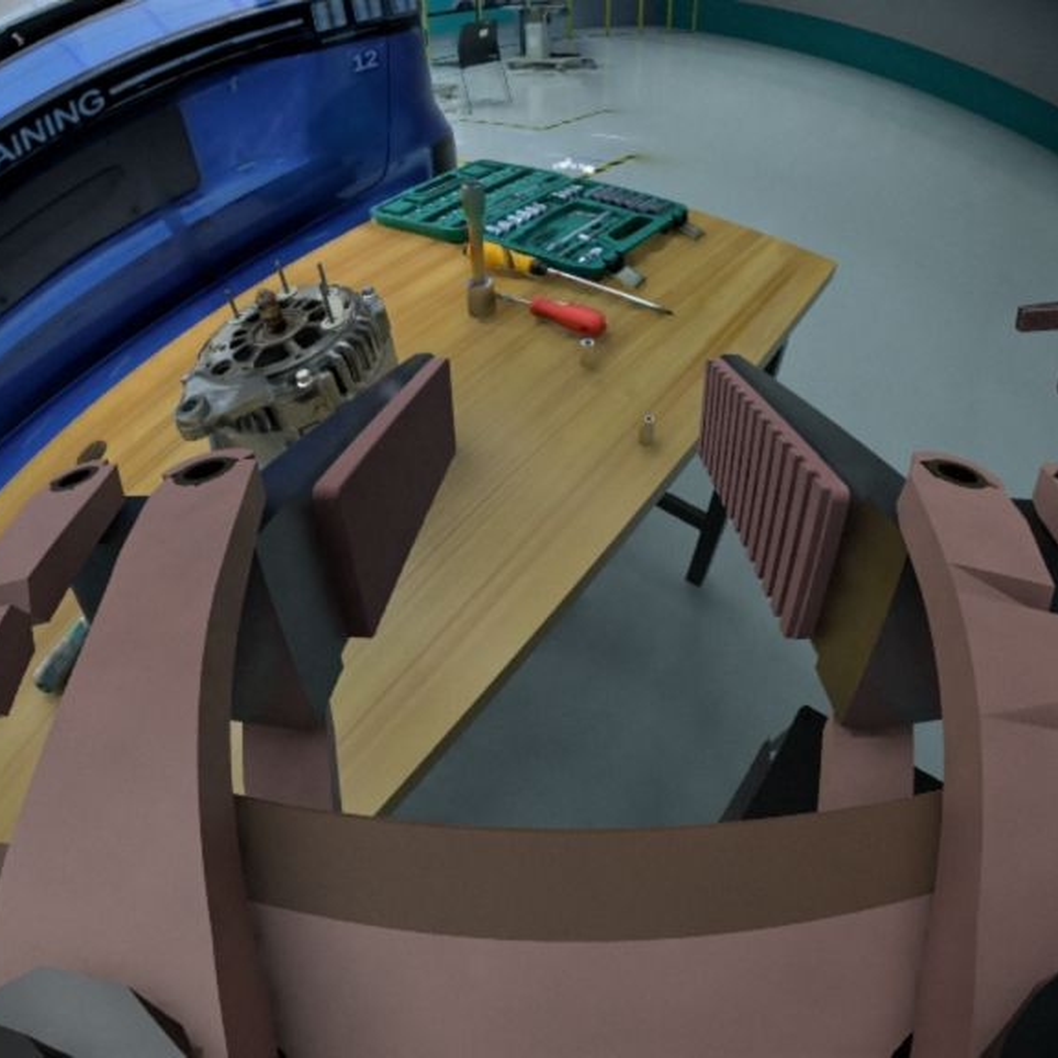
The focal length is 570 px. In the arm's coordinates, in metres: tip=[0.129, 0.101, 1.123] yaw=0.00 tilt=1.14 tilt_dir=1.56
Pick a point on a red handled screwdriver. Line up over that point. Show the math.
Red handled screwdriver: pixel (577, 316)
Going straight down, the gripper lands at: (568, 843)
Error right in the picture ≈ 0.007 m
Error up in the picture ≈ 0.383 m
Picture right, in the arm's axes = (cos(yaw), sin(yaw)) = (cos(0.00), sin(0.00)) = (1.000, 0.000)
Picture up, in the arm's axes = (-sin(yaw), cos(yaw)) = (0.000, 1.000)
Move = error right × picture right + error up × picture up = 0.007 × (1.000, 0.000) + 0.383 × (0.000, 1.000) = (0.007, 0.383) m
Target = tip + move = (0.129, 0.101) + (0.007, 0.383) = (0.136, 0.484) m
Length of the move = √(0.007² + 0.383²) = 0.383 m
Lined up before moving (within 0.02 m)? 0.383 ≥ 0.02, so no
